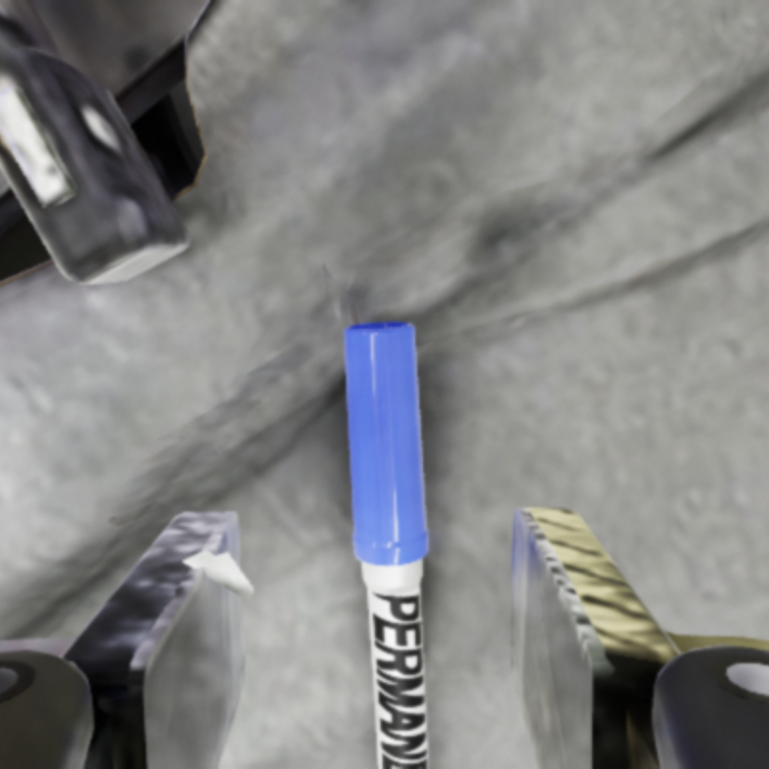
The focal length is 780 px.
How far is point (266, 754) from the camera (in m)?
0.17
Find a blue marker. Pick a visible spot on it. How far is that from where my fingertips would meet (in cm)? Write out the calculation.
Where the fingertips would meet: at (378, 593), depth: about 9.4 cm
Blue marker: at (406, 752), depth: about 16.2 cm
Ahead = object depth - fingertip depth = 16.2 - 9.4 = 6.8 cm
Right of the fingertips: about 0.5 cm
Down from the fingertips: about 5.1 cm
Distance = sqrt(ahead^2 + right^2 + down^2) = sqrt(6.8^2 + 0.5^2 + 5.1^2) = 8.5 cm
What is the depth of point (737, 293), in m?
0.16
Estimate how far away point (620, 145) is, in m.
0.14
